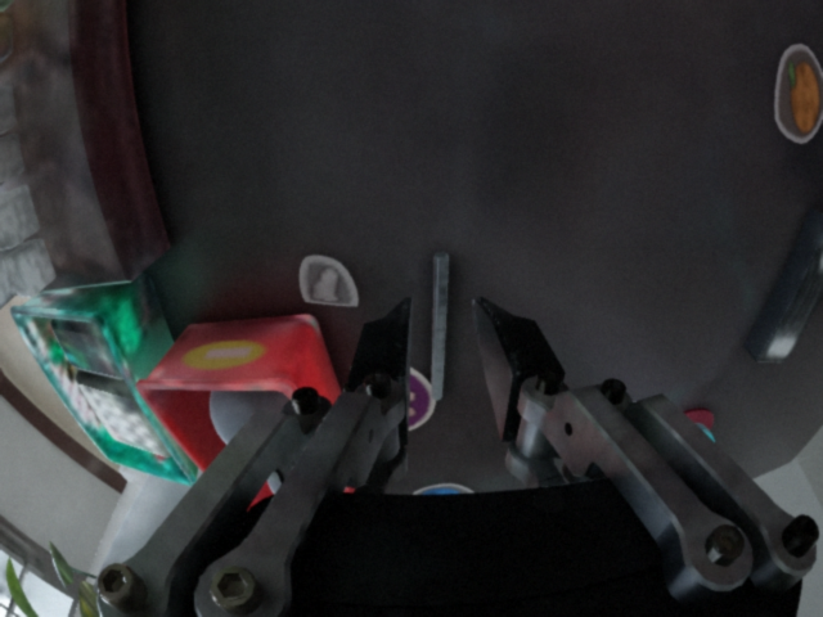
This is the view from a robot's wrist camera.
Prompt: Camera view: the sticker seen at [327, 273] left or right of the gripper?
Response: Left

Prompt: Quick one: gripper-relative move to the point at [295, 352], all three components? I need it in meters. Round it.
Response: Left: 0.06 m, down: 0.03 m, forward: 0.01 m

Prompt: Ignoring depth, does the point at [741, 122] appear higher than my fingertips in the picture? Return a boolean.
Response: True

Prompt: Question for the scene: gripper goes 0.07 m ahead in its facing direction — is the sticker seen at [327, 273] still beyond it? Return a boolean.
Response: False

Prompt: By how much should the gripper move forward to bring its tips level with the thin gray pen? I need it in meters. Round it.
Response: 0.03 m

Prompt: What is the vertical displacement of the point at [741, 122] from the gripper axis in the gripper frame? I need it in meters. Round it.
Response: Up: 0.09 m

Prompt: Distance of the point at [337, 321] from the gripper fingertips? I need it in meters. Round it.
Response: 0.07 m

